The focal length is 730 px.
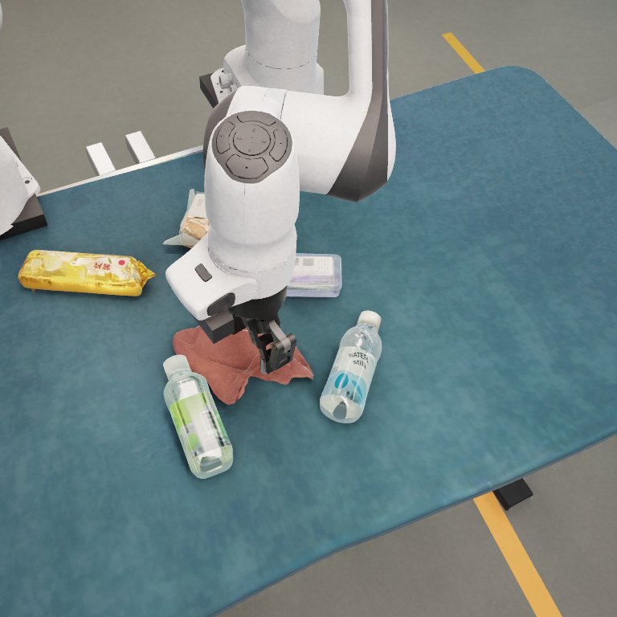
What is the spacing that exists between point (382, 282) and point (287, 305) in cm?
14.8

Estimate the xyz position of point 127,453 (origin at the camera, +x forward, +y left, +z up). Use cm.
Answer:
(90.5, 22.4, -17.9)

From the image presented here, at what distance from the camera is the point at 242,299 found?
731mm

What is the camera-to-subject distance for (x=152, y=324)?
1012 millimetres

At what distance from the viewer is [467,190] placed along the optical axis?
3.910 feet

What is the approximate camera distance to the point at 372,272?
1.086 meters

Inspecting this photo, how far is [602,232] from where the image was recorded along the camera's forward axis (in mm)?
1158

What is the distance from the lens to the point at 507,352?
1.021 meters

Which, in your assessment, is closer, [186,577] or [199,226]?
[186,577]

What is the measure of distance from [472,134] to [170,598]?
2.912 ft

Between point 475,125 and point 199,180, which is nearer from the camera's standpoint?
point 199,180

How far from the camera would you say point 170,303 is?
1.034 meters

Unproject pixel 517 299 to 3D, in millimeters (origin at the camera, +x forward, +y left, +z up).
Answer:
(1074, -307, 14)

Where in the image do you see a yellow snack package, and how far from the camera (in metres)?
(99, 271), 1.019 metres

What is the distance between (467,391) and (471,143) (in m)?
0.485

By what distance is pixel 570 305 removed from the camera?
1.073 meters

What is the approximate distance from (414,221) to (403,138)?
0.186 m

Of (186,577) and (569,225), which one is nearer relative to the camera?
(186,577)
